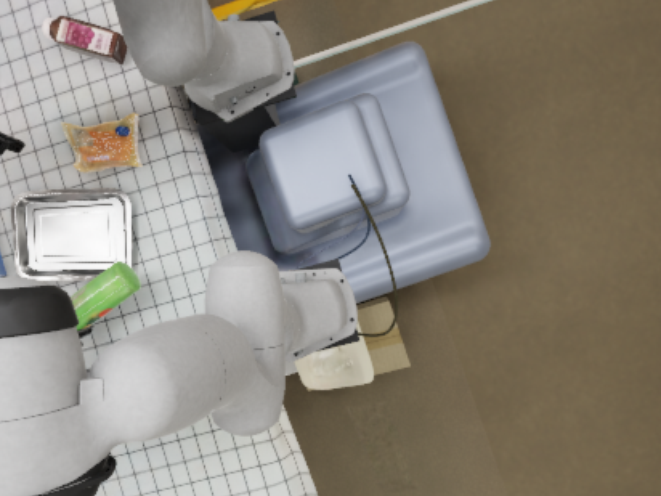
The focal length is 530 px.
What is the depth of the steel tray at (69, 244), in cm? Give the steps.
Physical size ≈ 25.5 cm
Edge pixels: (13, 234), (131, 234)
Size in the image = 131 - 13 = 118 px
Depth = focal length · physical size / size in the image = 530 · 25.5 / 118 = 114.5 cm
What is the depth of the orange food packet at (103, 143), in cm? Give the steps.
Physical size ≈ 14.2 cm
Edge pixels: (70, 147), (137, 139)
Size in the image = √((137 - 70)² + (147 - 139)²) = 67 px
Depth = focal length · physical size / size in the image = 530 · 14.2 / 67 = 112.3 cm
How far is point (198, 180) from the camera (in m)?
1.075
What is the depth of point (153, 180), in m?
1.076
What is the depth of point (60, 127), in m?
1.088
